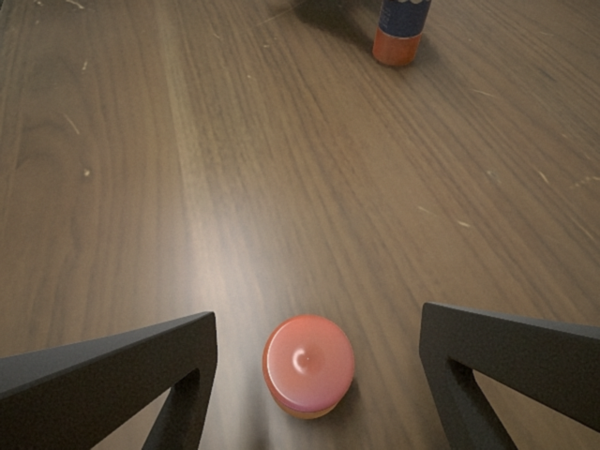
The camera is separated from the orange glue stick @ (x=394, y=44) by 20.0 cm.
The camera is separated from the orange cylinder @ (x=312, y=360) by 9.7 cm.
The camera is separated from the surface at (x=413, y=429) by 10.9 cm.
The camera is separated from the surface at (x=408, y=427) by 11.0 cm.
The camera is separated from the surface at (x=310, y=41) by 22.7 cm.
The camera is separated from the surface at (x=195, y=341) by 6.8 cm.
